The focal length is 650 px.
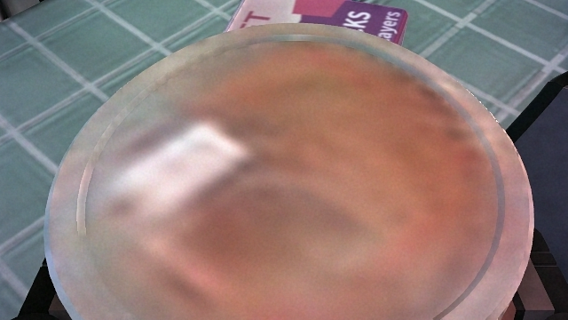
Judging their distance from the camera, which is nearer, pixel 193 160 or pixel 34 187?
pixel 193 160

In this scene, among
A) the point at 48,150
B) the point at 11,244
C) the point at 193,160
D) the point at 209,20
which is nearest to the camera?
the point at 193,160

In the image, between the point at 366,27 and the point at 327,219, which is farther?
the point at 366,27

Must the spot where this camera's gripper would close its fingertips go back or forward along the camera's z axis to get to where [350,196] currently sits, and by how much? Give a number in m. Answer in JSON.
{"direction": "back", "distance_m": 0.034}

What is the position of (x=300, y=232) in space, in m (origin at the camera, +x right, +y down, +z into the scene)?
(0.003, 0.012, 0.111)

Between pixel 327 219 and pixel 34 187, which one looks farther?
pixel 34 187

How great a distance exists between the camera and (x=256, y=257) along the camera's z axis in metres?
0.11

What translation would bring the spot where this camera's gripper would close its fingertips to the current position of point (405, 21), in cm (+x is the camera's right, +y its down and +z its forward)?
(4.5, -6.9, 10.8)

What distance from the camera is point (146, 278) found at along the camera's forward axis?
10.5 cm

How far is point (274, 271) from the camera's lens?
0.11 metres

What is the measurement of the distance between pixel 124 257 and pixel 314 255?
3.1cm

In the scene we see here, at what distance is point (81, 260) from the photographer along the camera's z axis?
105 mm

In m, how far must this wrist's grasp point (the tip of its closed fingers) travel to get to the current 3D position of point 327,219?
0.04

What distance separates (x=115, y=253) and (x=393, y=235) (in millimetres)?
46

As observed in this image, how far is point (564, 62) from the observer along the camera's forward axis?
1.011 ft

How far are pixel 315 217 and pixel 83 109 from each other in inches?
7.92

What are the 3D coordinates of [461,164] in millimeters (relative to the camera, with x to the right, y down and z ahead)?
(33, 1, 121)

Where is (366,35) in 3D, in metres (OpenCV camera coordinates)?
(0.018, -0.028, 0.145)

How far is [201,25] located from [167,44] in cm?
2.1

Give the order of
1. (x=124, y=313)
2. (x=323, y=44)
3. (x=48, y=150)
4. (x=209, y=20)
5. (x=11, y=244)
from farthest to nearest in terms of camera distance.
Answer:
(x=209, y=20) > (x=48, y=150) > (x=11, y=244) > (x=323, y=44) > (x=124, y=313)

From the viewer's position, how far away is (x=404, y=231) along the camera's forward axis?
0.11 metres

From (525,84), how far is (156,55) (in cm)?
17.2

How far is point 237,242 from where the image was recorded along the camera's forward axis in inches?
4.30

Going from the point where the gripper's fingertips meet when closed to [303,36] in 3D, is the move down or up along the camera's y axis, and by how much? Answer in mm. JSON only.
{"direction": "up", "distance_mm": 42}

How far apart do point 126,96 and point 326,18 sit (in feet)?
0.46

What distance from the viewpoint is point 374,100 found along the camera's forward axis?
0.13 metres

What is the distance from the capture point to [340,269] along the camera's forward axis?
0.348 feet
